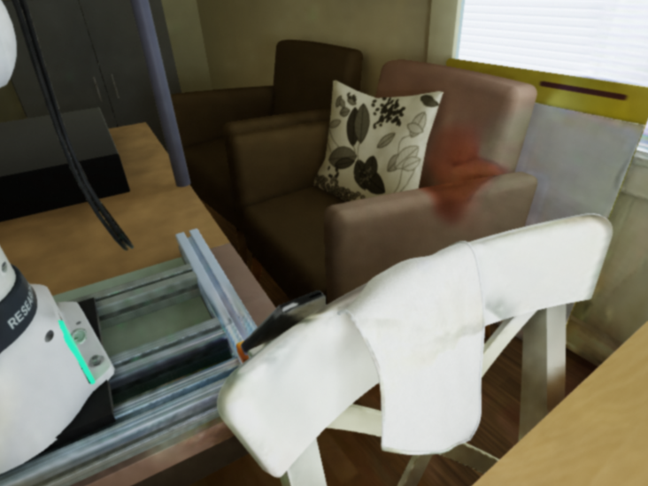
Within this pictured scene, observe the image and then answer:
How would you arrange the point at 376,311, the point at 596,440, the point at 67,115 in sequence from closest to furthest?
the point at 376,311
the point at 596,440
the point at 67,115

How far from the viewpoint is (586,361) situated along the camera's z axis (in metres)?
1.435

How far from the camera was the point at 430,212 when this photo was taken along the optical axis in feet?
3.466

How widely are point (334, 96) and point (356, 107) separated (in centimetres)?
12.5

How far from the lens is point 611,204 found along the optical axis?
3.819 ft

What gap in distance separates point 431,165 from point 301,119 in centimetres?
59.1

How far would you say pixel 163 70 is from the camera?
2.700 ft

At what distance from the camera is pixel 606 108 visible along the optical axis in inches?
43.94

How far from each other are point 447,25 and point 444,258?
130.7 centimetres

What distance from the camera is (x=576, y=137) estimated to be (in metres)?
1.189

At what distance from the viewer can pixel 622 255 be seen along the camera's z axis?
49.29 inches

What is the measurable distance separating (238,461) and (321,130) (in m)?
1.120

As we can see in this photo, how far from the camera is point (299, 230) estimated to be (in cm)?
135.0

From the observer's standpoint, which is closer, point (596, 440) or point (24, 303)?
point (24, 303)

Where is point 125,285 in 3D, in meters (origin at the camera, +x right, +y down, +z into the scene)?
(-0.277, 0.059, 0.592)

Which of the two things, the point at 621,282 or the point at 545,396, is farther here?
the point at 621,282

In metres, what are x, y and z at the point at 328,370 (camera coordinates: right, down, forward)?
(0.004, 0.106, 0.357)
